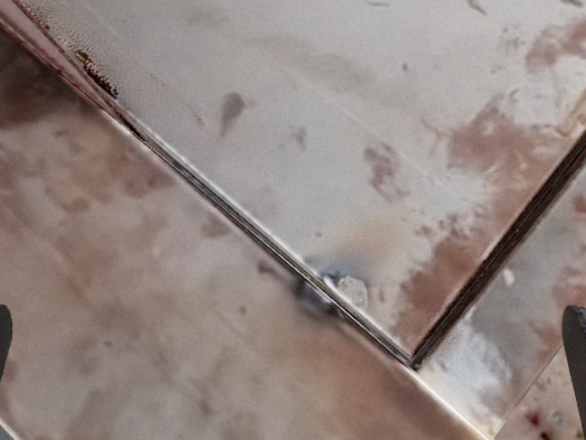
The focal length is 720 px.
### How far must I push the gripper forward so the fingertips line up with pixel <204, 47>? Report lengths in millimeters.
161 mm.

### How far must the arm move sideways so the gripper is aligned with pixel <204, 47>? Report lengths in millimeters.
Left: 40 mm.

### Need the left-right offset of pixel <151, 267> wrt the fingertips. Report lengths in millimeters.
Left: 54 mm.

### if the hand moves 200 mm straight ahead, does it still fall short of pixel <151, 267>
No.

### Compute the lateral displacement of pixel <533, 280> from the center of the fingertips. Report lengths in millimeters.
Right: 81 mm.

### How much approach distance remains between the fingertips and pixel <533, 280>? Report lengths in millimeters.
88 mm.

